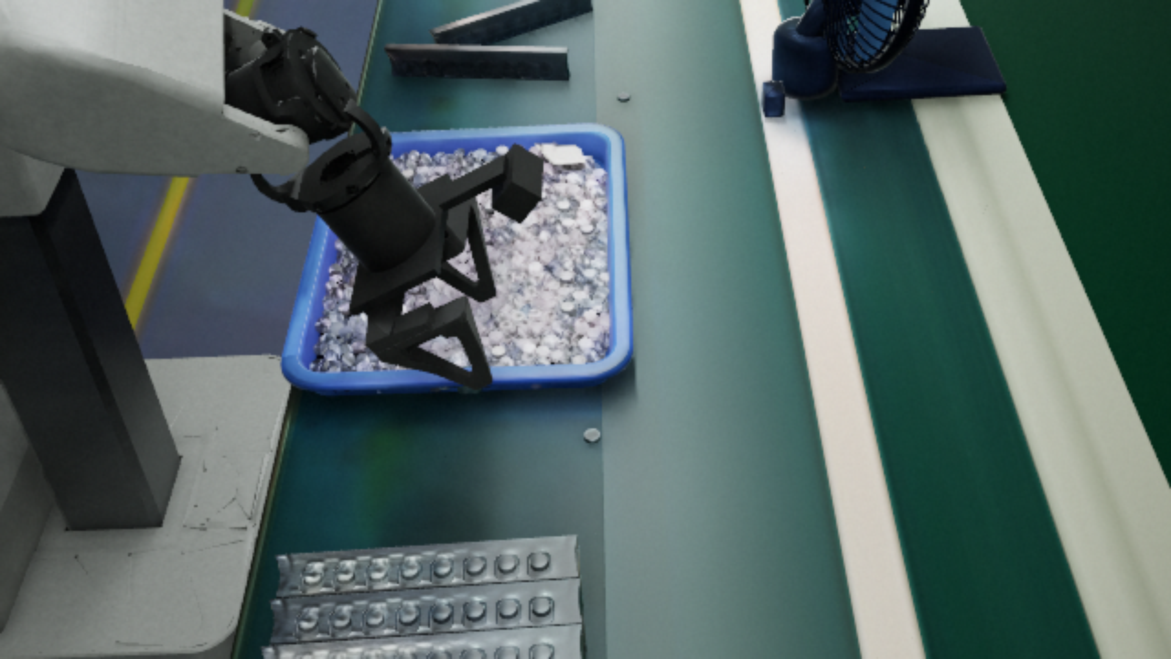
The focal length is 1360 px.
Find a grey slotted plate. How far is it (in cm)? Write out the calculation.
Pixel: (469, 59)
Edges: (389, 60), (568, 64)
Size in the image = sqrt((568 - 389)^2 + (64 - 60)^2) = 179 px
Physical size: about 18.5 cm
Distance = focal length * physical size / size in the image = 1360 * 18.5 / 179 = 140.6 cm
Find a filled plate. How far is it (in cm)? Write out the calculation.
Pixel: (355, 614)
Edges: (274, 618), (579, 605)
Size in the image = sqrt((579 - 274)^2 + (618 - 605)^2) = 305 px
Physical size: about 18.3 cm
Distance = focal length * physical size / size in the image = 1360 * 18.3 / 305 = 81.6 cm
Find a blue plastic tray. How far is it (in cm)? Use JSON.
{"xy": [516, 378], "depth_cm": 101.9}
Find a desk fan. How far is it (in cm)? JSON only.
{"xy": [805, 74], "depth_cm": 131.4}
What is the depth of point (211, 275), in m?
2.450
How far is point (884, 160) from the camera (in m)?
1.256
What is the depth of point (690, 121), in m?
1.321
